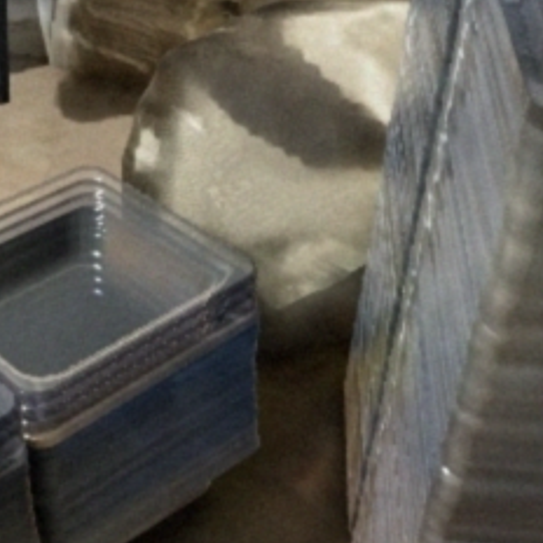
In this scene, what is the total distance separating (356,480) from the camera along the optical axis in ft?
1.469

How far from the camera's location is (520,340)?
0.820ft

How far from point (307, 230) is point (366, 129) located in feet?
0.169

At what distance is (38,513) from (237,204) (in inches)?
6.77

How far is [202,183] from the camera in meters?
0.492

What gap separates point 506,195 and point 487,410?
2.25 inches

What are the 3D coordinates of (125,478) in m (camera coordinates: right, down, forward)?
(-0.053, 0.074, 0.402)

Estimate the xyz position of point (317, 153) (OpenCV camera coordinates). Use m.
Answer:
(0.020, -0.052, 0.493)

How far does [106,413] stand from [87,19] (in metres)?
0.461

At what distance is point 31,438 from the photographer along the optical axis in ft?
1.188

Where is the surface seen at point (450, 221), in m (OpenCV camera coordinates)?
(0.047, -0.013, 0.295)

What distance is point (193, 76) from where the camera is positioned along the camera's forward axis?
18.52 inches

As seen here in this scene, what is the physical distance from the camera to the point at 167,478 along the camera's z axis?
41.9 cm

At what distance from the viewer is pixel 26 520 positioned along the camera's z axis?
14.67 inches

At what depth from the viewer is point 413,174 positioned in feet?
1.208

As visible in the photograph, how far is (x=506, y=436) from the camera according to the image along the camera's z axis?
0.268 meters
